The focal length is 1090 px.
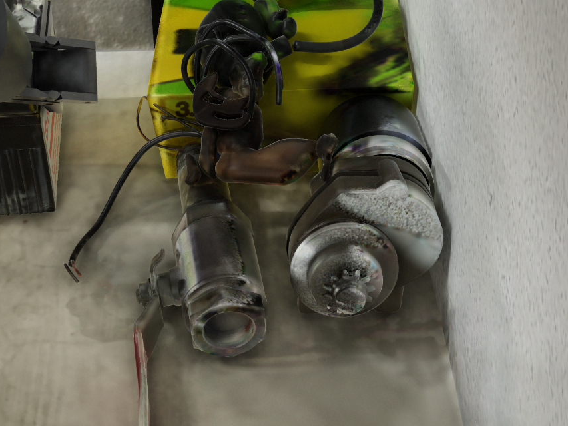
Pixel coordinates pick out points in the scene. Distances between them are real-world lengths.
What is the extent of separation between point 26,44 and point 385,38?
25.6 cm

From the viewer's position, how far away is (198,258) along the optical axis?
1.862 ft

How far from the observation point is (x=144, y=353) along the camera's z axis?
21.82 inches

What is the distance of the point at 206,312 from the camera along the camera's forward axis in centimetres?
54.5

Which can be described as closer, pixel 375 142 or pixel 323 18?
pixel 375 142

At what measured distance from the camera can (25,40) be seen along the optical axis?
49.5 cm

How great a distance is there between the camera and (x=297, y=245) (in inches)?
21.74

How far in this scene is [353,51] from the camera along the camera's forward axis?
2.179 feet

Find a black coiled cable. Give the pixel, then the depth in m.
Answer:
(222, 41), 0.589 m

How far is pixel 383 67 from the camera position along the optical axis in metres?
0.652

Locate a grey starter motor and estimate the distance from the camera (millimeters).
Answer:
(371, 229), 546 millimeters

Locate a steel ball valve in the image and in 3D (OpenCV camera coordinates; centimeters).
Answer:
(228, 305), at (-2.8, 4.6, 54.4)

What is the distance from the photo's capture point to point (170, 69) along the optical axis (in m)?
0.650

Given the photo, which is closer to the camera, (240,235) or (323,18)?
(240,235)

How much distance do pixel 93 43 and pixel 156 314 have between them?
0.473 ft

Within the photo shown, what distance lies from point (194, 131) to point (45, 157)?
87 millimetres

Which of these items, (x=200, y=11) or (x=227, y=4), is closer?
(x=227, y=4)

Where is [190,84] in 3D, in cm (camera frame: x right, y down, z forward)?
(-5.3, -7.3, 61.7)

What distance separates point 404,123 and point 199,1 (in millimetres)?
179

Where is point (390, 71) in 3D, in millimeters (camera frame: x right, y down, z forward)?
(64, -84, 649)
